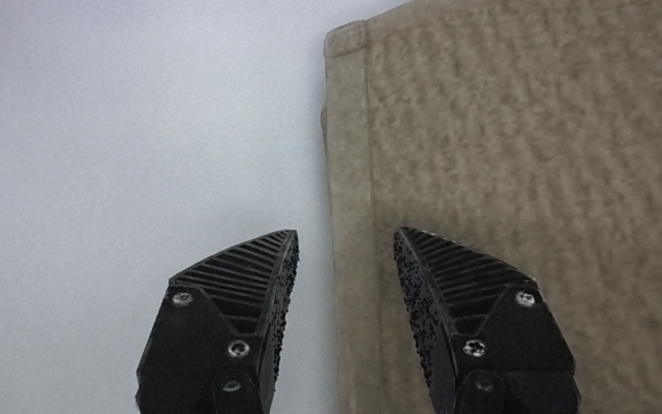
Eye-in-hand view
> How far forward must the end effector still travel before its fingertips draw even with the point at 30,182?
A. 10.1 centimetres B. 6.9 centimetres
A. 10.1 centimetres
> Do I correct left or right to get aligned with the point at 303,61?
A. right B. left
B. left
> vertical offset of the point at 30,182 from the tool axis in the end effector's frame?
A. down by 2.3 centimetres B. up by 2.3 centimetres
A. down by 2.3 centimetres
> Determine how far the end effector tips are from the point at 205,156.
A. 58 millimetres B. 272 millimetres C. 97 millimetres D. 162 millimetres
C. 97 millimetres
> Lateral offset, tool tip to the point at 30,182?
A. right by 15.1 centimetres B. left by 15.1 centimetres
B. left by 15.1 centimetres
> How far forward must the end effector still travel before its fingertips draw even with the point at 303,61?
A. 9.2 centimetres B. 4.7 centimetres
A. 9.2 centimetres
